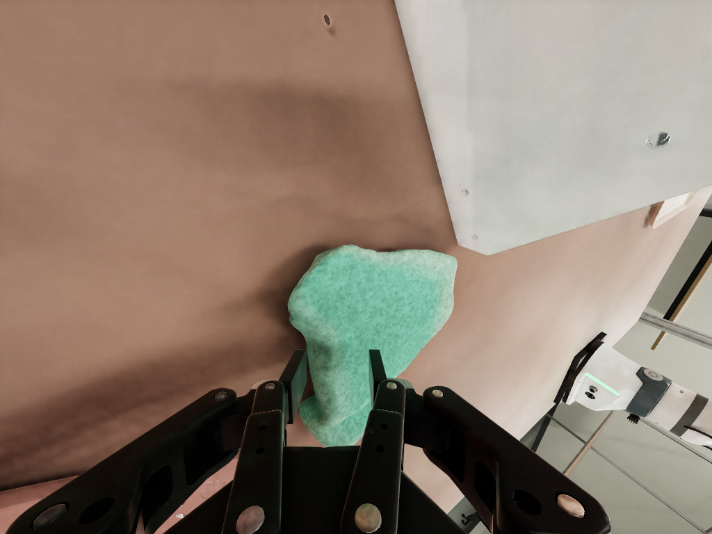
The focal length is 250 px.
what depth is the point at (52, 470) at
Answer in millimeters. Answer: Approximately 130 mm.
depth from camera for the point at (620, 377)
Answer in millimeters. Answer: I'd say 661 mm.
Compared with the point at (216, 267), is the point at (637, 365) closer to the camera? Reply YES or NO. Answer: NO
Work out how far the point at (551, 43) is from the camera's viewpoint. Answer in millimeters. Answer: 95 mm.
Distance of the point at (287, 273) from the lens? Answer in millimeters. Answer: It's 157 mm away.
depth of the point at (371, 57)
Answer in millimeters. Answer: It's roughly 135 mm from the lens.
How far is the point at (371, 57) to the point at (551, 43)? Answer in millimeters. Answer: Just about 82 mm.
